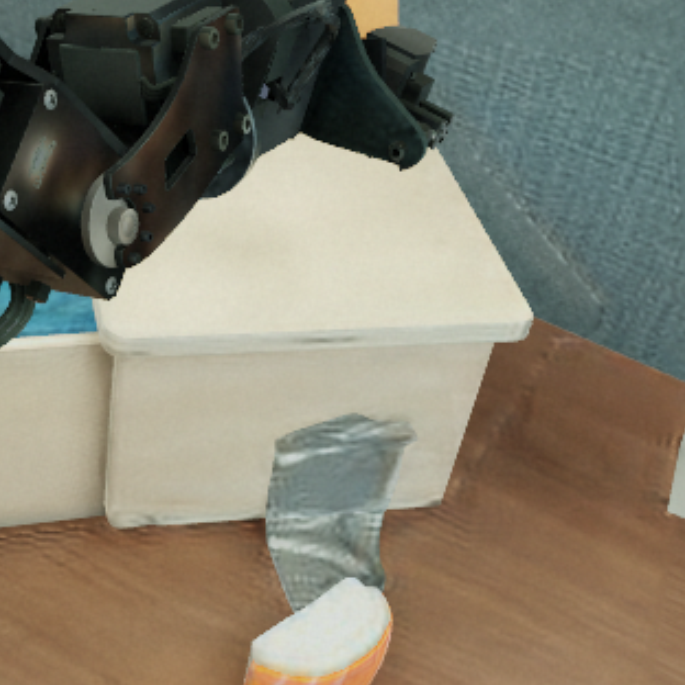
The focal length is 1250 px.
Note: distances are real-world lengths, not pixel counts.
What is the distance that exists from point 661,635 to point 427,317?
15.5 centimetres

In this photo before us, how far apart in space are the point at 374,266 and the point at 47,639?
17.1 centimetres

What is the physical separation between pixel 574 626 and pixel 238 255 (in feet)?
0.606

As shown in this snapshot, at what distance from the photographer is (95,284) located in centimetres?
26.6

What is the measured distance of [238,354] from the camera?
418mm

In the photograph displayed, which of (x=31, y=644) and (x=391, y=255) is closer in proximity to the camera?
(x=31, y=644)

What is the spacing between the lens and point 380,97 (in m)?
0.347

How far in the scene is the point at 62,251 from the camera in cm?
25.4

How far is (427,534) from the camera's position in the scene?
48.8 cm

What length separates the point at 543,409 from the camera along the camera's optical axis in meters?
0.559

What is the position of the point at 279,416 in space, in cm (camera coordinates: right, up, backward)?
(-2.2, -2.6, -44.2)

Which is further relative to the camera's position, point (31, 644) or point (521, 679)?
point (521, 679)

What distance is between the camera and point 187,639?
0.428 meters

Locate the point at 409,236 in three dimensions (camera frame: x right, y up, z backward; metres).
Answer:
(0.024, 0.039, -0.460)

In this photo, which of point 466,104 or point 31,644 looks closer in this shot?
point 31,644

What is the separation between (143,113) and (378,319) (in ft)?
0.501

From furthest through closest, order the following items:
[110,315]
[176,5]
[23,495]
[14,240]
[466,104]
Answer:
[466,104] → [23,495] → [110,315] → [176,5] → [14,240]

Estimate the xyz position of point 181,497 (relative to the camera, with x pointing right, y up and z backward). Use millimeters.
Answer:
(-59, -57, -457)

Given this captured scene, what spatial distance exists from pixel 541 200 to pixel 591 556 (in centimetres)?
17.8

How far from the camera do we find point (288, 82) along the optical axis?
13.12 inches

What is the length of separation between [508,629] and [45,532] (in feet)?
0.568

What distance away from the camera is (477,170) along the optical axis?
59.9 centimetres

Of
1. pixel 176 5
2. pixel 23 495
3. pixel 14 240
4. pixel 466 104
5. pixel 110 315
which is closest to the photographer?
pixel 14 240
